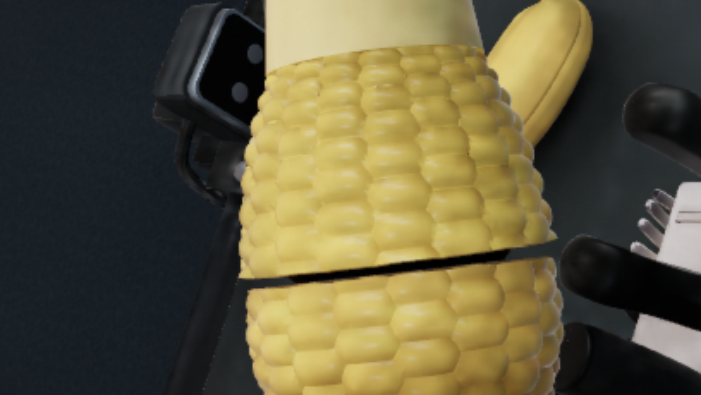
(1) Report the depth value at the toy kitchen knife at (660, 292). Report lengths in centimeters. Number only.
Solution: 21.6
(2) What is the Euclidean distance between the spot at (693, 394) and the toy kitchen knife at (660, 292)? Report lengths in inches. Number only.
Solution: 0.8
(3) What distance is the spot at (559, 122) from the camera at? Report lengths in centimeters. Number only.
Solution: 42.5
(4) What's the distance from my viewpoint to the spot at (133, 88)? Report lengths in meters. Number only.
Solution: 0.860
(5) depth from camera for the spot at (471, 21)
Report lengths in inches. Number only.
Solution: 5.5
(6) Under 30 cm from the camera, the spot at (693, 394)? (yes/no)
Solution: Yes.
